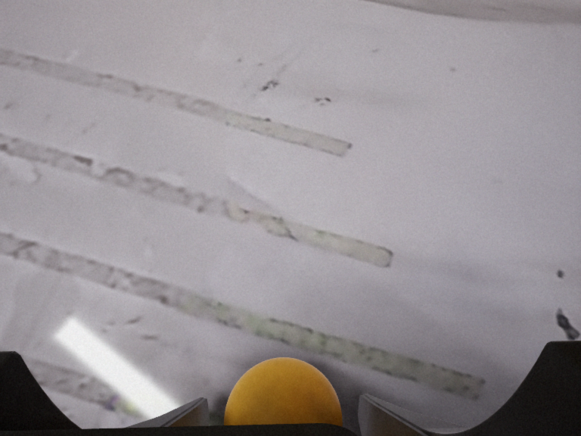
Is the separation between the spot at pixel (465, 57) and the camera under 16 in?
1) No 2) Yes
2

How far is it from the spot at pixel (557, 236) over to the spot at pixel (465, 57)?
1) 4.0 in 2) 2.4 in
1

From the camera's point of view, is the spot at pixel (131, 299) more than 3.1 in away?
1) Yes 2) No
1

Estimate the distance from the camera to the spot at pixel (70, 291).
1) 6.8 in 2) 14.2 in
1

